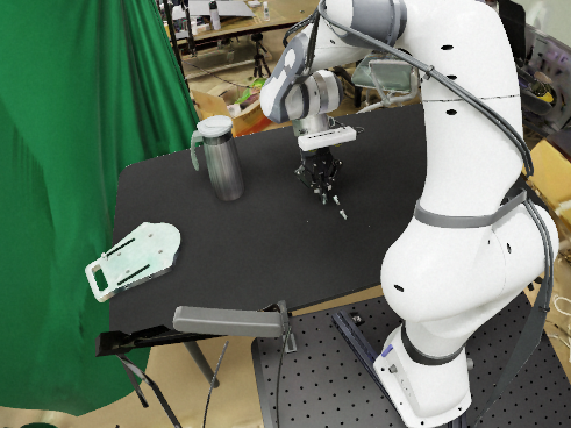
Query: Can you tell how far the metal plate at pixel column 133, row 263 is from the camera, in millimeters?
Result: Depth: 855 mm.
Query: Tell me the distance from the camera to the white lid at pixel column 216, row 129. (in millimeters)
Result: Somewhere near 847 mm.
Query: Depth estimate for the silver container at pixel column 220, row 169, please. (in millimeters)
Result: I'd say 922 mm.
Query: is pixel column 25, row 95 behind pixel column 197, row 172 depth-wise
(yes/no)
Result: no
Query: Depth ordering question: pixel column 166, row 140 in front of pixel column 42, row 232 relative to the camera? (yes/no)
Result: no
Query: Judging from the image, how far is the silver container at pixel column 220, row 169 from the metal plate at pixel column 133, row 263, in millimeters?
Result: It comes to 336 mm.
Query: Which is closer to where the photo was taken from, pixel column 465, row 118 or pixel column 215, row 168?
Result: Pixel column 465, row 118 is closer to the camera.
Query: Tell me how far into the scene pixel column 99, row 195 sits, measured from the camera. (in millimeters)
Result: Close to 1019 mm.
